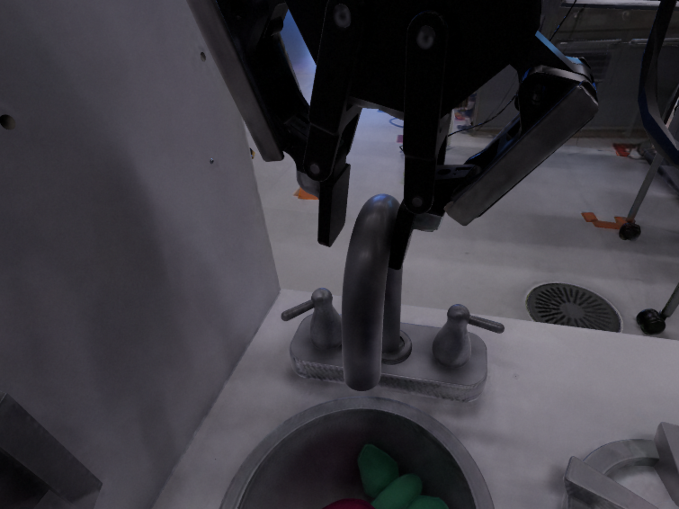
[request] Of the toy tap spout near [375, 298] and point [532, 370], which is a longer way from the camera?
[reply] point [532, 370]
[request] I want to know how far the toy tap knob near [451, 343] is from the camera. Say it as you would aloud.
[reply] twenty-six centimetres
[request] What's the range from the camera to point [272, 57]? Say it as you would aloud.
[reply] sixteen centimetres
[request] Camera-to-point [664, 149] range? Say it as you would aloud.
[reply] eleven centimetres
